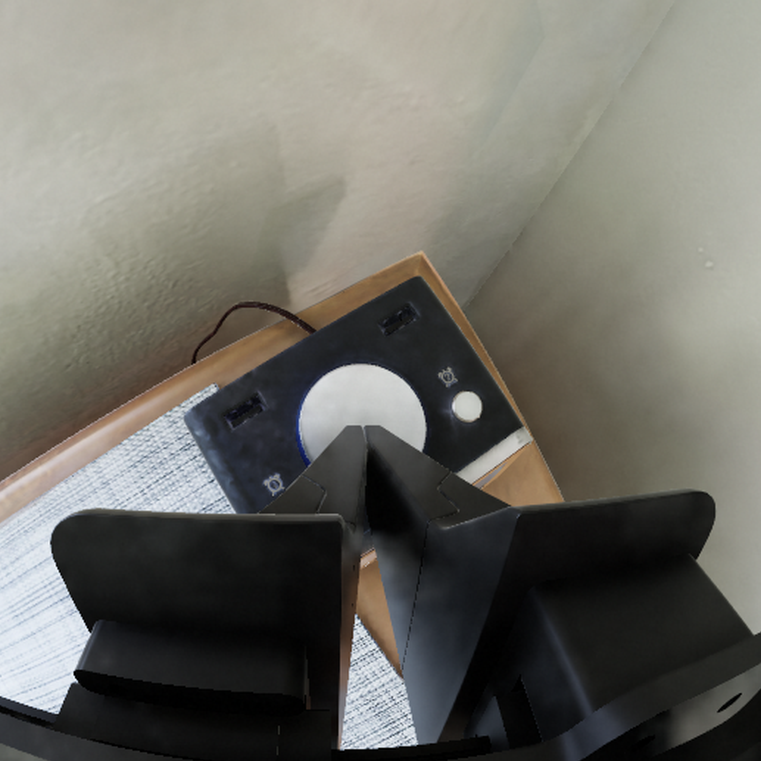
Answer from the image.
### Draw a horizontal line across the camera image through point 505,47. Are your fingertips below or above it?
Below

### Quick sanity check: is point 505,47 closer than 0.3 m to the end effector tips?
Yes

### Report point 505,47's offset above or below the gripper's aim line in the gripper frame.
165 mm up

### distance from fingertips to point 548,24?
Roughly 260 mm

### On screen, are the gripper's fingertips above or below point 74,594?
Above

